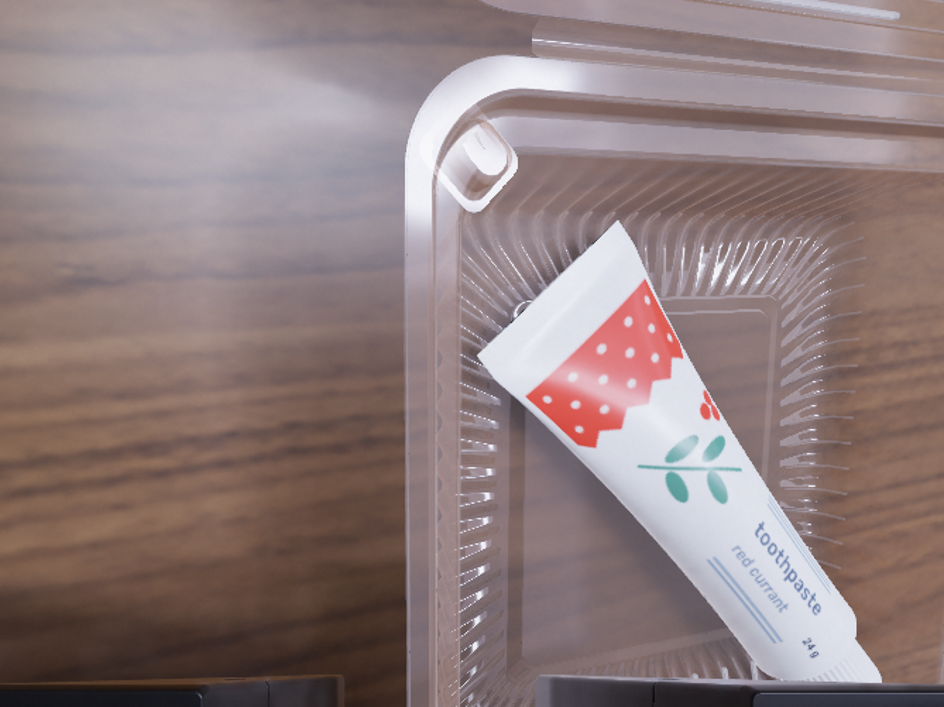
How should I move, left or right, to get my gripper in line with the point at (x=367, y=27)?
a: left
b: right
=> a: left
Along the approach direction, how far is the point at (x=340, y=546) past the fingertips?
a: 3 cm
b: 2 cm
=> b: 2 cm
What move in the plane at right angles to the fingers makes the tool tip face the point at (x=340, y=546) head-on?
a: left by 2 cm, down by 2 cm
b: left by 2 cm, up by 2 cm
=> b: left by 2 cm, up by 2 cm
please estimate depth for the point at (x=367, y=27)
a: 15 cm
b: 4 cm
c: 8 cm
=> a: 15 cm
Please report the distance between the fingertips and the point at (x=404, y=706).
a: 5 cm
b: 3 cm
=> b: 3 cm
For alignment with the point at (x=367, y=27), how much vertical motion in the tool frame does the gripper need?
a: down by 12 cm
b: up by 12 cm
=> b: up by 12 cm
